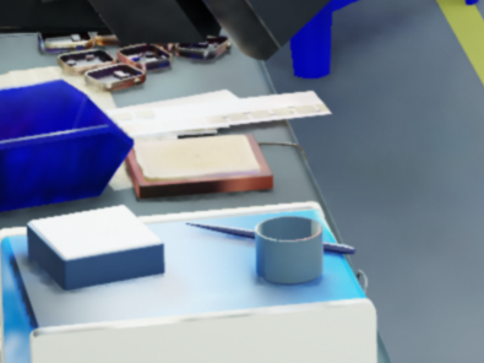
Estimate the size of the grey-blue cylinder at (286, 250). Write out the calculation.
True size ≈ 4.5 cm
Edges: (256, 250), (323, 250)
Apparent size = 323 - 256 = 67 px
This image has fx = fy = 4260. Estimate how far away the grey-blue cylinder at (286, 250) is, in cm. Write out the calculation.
Depth = focal length · true size / apparent size = 4260 · 4.5 / 67 = 286.1 cm
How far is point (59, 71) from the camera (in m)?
3.606
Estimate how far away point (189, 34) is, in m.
3.175
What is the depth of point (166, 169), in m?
3.348
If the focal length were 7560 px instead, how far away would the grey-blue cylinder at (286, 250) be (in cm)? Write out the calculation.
Depth = focal length · true size / apparent size = 7560 · 4.5 / 67 = 507.8 cm
